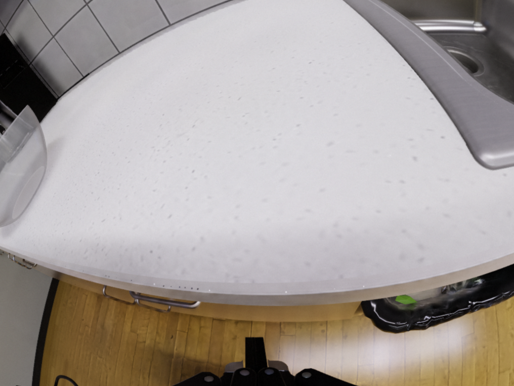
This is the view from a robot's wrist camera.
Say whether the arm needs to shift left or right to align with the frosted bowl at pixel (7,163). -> Left
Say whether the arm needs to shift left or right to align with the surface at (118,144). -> Left
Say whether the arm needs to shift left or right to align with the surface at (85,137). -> Left
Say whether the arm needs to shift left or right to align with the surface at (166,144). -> Left
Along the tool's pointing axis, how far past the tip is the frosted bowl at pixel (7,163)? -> 28 millimetres
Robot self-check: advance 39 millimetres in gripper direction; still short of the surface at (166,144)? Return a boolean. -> False
